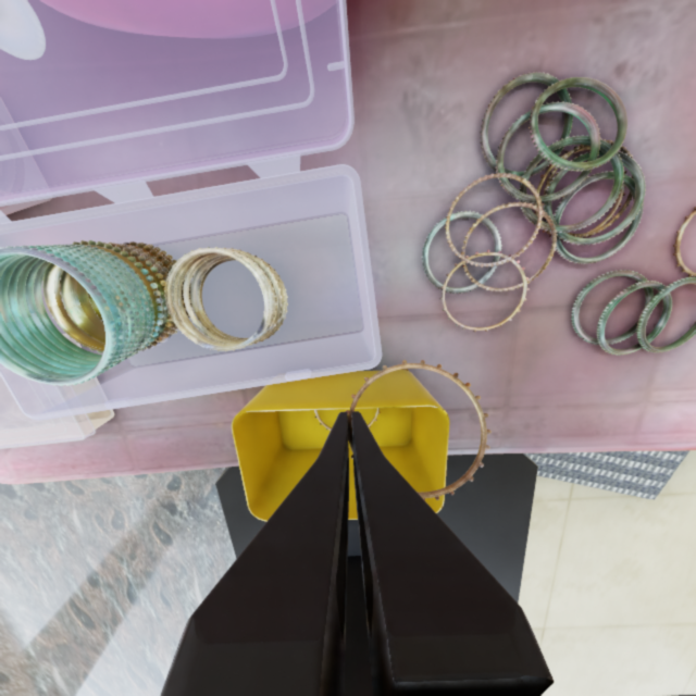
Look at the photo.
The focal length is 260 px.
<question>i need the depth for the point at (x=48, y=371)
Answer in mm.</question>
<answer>roughly 142 mm</answer>
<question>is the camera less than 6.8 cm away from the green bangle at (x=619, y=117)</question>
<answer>no</answer>
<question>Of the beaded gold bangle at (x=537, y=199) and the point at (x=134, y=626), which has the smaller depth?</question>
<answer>the beaded gold bangle at (x=537, y=199)</answer>
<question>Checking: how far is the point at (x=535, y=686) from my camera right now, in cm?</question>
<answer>roughly 3.3 cm</answer>
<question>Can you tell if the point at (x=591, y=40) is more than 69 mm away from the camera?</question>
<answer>yes</answer>
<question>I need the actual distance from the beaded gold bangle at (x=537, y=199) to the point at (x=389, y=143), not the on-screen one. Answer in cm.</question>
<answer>roughly 9.9 cm</answer>
